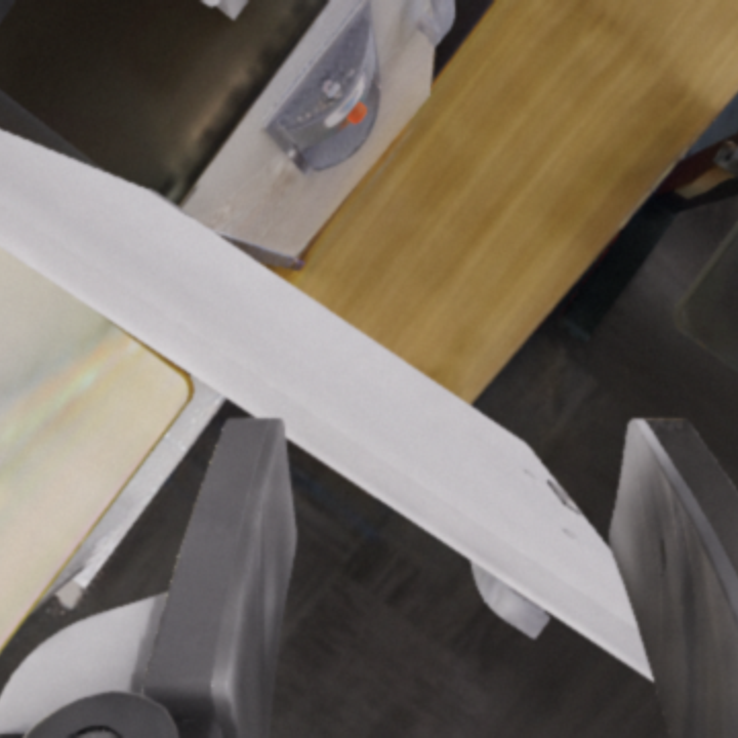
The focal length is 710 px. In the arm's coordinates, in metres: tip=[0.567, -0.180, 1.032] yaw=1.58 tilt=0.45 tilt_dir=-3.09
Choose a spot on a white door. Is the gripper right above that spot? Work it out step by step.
White door: pixel (503, 521)
Going straight down, the gripper lands at: (414, 313)
Gap right in the image: about 0.019 m
Gap up in the image: about -0.036 m
Image right, in the arm's axes = (cos(yaw), sin(yaw)) = (cos(1.58), sin(1.58)) = (-0.009, 1.000)
Image up, in the arm's axes = (-sin(yaw), cos(yaw)) = (-1.000, -0.009)
Move = gap right * image right + gap up * image up = 0.019 * (-0.009, 1.000) + (-0.036) * (-1.000, -0.009) = (0.036, 0.019) m
New position = tip + move = (0.567, -0.180) + (0.036, 0.019) = (0.603, -0.161) m
Length of the move = sqrt(0.036^2 + 0.019^2) = 0.041 m
Lined up (within 0.02 m)? 0.041 >= 0.02, so no
